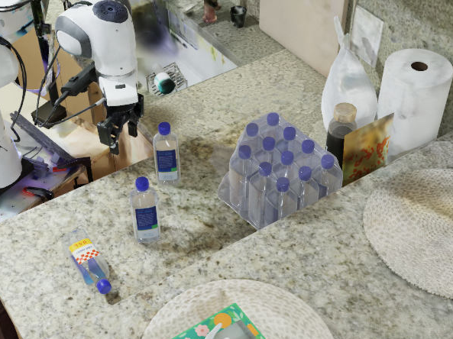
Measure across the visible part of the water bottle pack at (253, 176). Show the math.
True size ≈ 28.9 cm
Endpoints: (217, 195), (317, 143)
Size in the image = √((317 − 217)² + (195 − 143)²) = 113 px
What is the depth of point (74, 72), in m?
2.52
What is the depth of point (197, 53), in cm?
251.7
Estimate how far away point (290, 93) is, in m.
2.11
